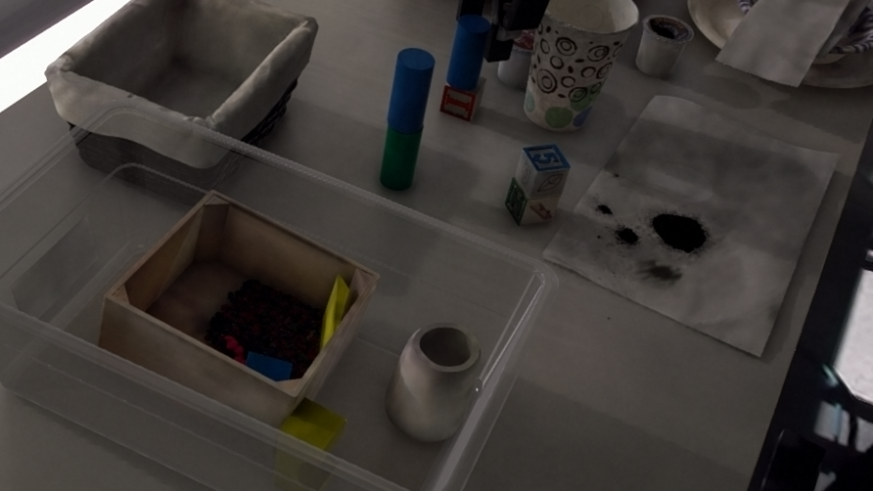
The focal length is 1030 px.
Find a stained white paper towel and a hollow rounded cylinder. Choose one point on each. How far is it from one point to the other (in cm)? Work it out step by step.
Stained white paper towel: pixel (671, 200), depth ≈ 88.8 cm
Hollow rounded cylinder: pixel (431, 399), depth ≈ 64.8 cm
Offset across the image ≈ 26.3 cm
Depth offset = 88.8 - 64.8 = 24.0 cm
Straight-line distance = sqrt(offset across the image^2 + depth offset^2) = sqrt(26.3^2 + 24.0^2) = 35.6 cm
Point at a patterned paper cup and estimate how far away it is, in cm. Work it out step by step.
Position in the image: (576, 23)
Edge pixels: (534, 37), (609, 71)
Span in the image = sqrt((609 - 534)^2 + (71 - 37)^2) = 82 px
Physical span ≈ 7.2 cm
Distance from the camera = focal length * physical span / span in the image = 1030 * 7.2 / 82 = 90.4 cm
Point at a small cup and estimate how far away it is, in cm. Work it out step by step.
Position in the image: (664, 29)
Edge pixels: (642, 71), (674, 17)
Span in the image = sqrt((674 - 642)^2 + (71 - 17)^2) = 63 px
Physical span ≈ 6.0 cm
Distance from the camera = focal length * physical span / span in the image = 1030 * 6.0 / 63 = 98.1 cm
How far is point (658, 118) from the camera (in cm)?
96.7
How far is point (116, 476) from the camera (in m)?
0.636
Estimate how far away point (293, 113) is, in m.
0.911
